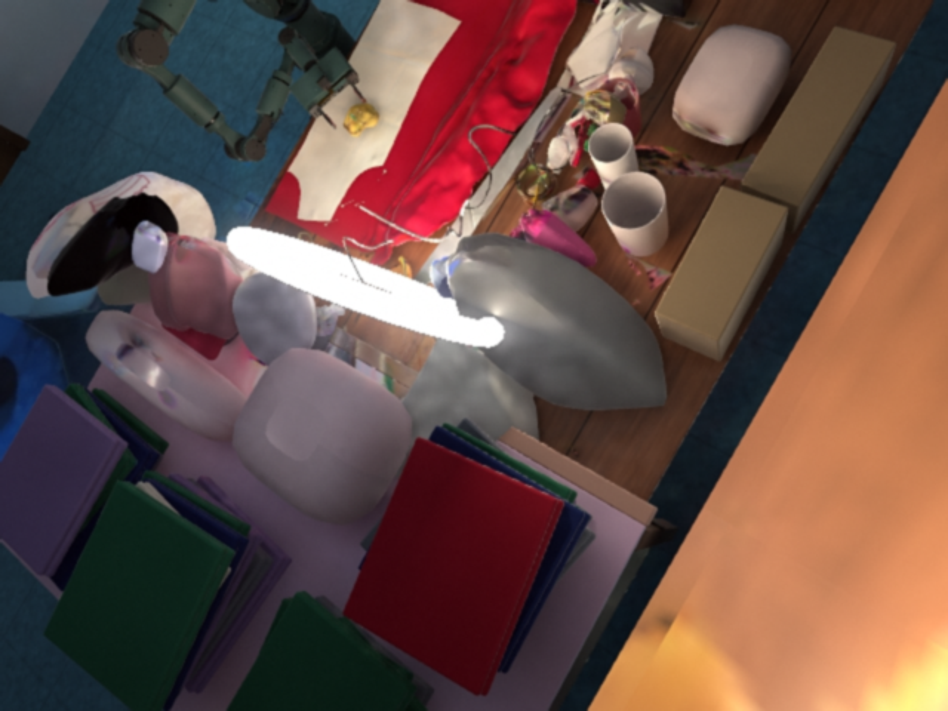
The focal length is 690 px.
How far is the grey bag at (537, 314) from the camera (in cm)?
130.0
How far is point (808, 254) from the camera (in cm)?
210.9
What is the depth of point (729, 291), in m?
1.186
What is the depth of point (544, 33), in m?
1.568
